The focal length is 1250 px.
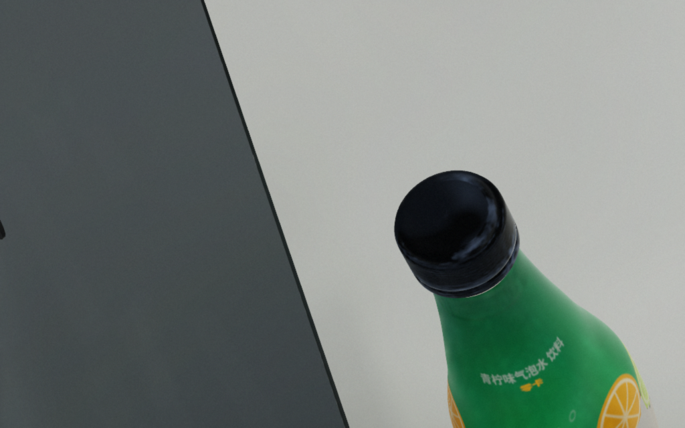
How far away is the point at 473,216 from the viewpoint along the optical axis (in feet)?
1.075

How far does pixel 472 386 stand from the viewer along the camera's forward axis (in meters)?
0.379

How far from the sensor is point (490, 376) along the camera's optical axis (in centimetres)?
37.0

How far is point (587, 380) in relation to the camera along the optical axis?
1.260ft

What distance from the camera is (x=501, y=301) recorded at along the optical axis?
0.345 metres

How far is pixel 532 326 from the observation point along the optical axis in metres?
0.358

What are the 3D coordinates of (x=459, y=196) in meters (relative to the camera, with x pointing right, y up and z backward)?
(0.031, 0.005, -0.333)

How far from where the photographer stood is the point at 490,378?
371 mm

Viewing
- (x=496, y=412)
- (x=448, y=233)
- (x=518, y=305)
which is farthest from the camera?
(x=496, y=412)

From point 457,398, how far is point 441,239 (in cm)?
8.9

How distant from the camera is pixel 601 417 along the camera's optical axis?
1.289ft

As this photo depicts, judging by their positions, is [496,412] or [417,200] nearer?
[417,200]

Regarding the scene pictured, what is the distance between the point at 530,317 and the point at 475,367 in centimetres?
2.5

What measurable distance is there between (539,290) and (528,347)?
0.017 meters

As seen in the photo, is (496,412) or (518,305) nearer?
(518,305)

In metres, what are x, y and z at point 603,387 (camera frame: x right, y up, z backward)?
(0.081, -0.054, -0.391)

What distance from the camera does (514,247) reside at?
0.335 metres

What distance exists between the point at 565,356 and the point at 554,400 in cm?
1.6

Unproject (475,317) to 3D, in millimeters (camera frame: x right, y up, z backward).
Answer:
(37, -29, -349)

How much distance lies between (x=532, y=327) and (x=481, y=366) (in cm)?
2.1

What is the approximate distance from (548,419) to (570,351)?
2.4 centimetres

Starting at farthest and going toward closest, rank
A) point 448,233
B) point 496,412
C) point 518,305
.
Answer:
point 496,412 → point 518,305 → point 448,233

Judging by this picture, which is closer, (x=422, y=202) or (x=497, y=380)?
(x=422, y=202)
